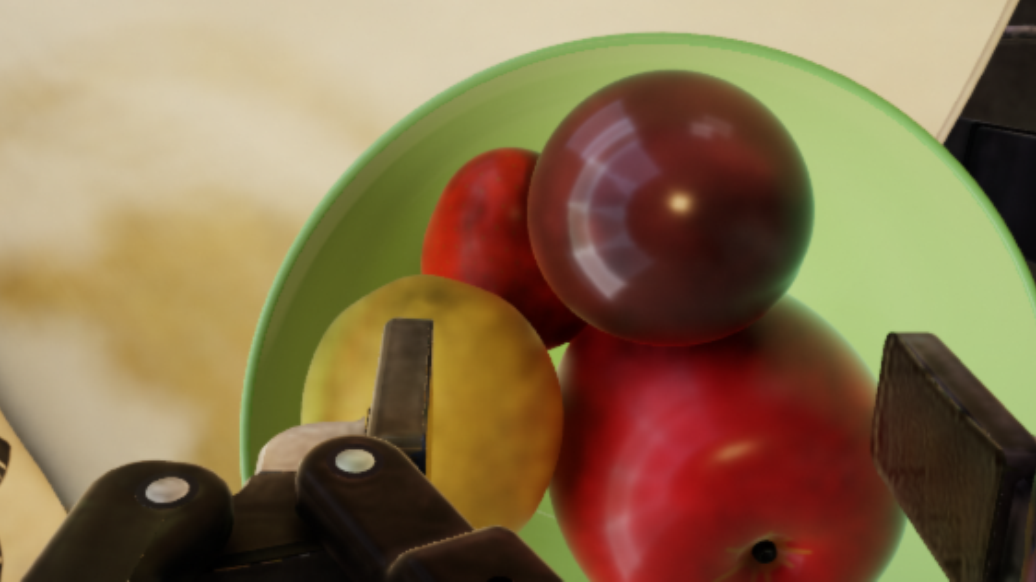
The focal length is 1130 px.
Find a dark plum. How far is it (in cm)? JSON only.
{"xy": [649, 240], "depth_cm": 19.8}
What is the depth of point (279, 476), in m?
0.125
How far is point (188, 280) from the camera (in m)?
0.289
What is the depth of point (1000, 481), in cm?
13.0
